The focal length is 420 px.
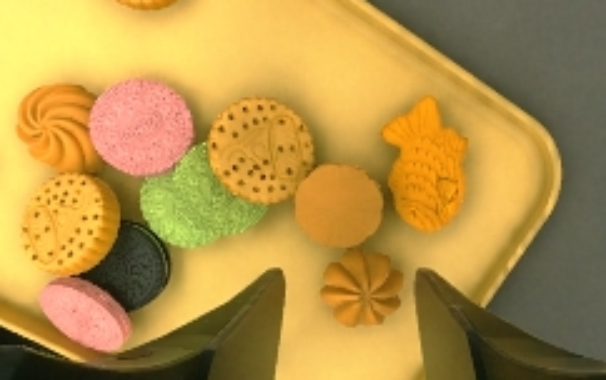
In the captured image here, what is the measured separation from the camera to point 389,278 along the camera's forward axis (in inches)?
8.30

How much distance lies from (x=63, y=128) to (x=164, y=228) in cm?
6.0

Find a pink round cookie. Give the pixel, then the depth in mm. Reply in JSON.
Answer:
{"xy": [66, 298], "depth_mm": 210}

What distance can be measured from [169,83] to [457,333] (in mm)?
183

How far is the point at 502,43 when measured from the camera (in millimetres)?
212

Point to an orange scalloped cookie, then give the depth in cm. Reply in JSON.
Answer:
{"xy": [356, 291], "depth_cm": 20.4}

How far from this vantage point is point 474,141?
0.694 feet

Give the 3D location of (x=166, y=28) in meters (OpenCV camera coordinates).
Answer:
(-0.060, -0.071, 0.221)

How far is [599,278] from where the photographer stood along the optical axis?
0.698ft

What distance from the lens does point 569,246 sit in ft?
0.701

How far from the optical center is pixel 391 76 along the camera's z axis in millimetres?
214

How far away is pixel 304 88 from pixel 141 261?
4.57 inches

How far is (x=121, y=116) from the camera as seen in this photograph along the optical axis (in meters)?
0.213

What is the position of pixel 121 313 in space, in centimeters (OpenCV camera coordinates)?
(-8.5, 6.3, 20.9)

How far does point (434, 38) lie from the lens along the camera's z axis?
21.5cm
